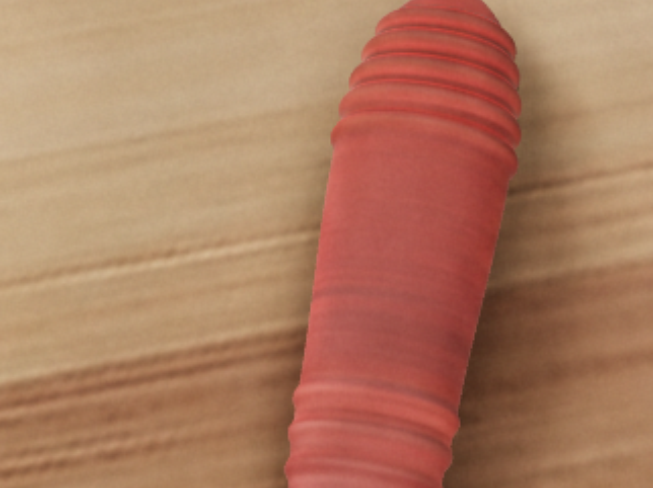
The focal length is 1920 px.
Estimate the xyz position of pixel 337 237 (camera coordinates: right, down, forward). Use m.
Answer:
(0.001, -0.001, 0.220)

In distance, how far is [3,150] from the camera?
0.243 m

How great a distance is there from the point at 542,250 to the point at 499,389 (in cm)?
1.9

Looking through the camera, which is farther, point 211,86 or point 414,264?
point 211,86

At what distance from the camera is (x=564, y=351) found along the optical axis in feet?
0.752

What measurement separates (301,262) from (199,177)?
1.8cm

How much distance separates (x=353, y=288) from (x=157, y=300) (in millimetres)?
30

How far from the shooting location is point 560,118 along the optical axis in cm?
24.4

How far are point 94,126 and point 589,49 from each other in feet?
0.212

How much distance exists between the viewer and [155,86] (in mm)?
247

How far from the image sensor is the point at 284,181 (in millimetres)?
241

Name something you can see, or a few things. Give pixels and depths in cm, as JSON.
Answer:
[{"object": "red-handled utensil", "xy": [392, 420], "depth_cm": 21.0}]

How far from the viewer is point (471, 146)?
0.224 m

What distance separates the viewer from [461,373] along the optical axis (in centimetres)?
21.5

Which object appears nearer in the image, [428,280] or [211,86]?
[428,280]

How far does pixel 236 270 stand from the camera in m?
0.235

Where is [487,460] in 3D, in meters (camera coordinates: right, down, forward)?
(0.019, 0.025, 0.223)
